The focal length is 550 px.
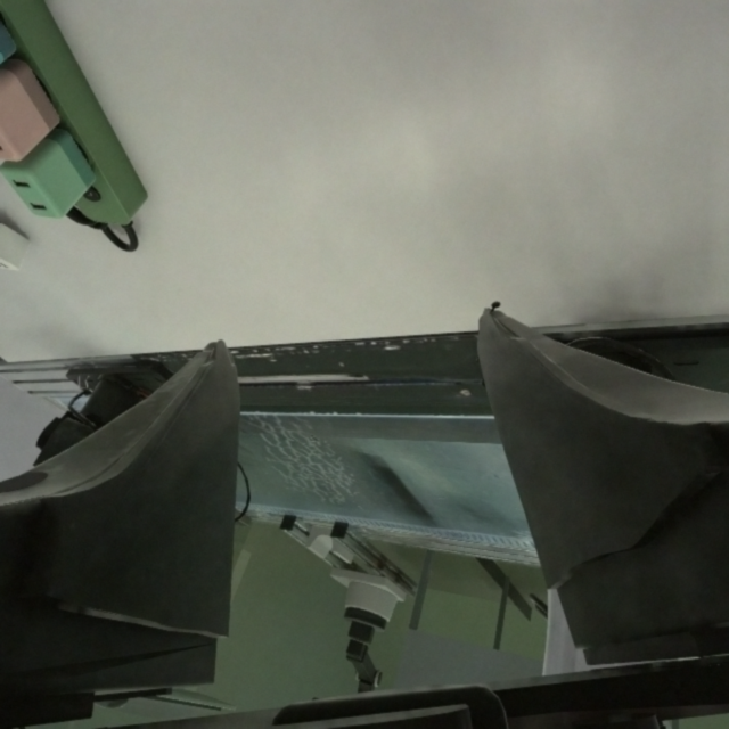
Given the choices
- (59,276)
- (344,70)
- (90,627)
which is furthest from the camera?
(59,276)

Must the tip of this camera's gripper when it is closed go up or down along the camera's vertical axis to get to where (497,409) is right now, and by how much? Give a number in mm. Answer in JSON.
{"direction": "down", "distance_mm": 21}

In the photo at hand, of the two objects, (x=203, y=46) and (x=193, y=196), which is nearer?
(x=203, y=46)

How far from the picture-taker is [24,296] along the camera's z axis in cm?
65.9

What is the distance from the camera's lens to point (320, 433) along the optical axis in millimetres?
724

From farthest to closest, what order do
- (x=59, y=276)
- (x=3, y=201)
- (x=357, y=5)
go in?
(x=59, y=276)
(x=3, y=201)
(x=357, y=5)

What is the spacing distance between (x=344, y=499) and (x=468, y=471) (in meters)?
0.296

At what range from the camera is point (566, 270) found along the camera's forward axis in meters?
0.381

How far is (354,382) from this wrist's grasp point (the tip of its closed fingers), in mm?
449

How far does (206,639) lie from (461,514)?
0.738 m

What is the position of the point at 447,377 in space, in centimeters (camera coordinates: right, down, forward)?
(7.9, 1.3, 53.0)

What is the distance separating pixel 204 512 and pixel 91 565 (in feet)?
0.146

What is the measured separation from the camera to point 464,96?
0.302 meters

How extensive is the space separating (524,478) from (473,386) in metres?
0.401

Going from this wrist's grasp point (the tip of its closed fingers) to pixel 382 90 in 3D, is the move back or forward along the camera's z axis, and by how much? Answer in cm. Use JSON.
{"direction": "forward", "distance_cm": 17.6}

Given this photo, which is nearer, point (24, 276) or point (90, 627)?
point (90, 627)

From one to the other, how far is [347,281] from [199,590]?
373mm

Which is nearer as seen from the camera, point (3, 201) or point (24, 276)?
point (3, 201)

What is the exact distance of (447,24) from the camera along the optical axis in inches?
10.84

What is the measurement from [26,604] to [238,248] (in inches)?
16.97

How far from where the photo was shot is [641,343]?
1.319ft

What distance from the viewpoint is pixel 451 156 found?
1.100ft

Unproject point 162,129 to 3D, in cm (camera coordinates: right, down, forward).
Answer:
(-14.1, -16.4, 38.5)

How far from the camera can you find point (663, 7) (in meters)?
0.243

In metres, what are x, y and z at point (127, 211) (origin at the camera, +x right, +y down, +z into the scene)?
(-0.183, -0.118, 0.425)

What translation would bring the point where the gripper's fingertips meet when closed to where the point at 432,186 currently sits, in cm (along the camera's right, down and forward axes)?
(4.5, -10.6, 21.9)

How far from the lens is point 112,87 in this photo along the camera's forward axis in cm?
36.8
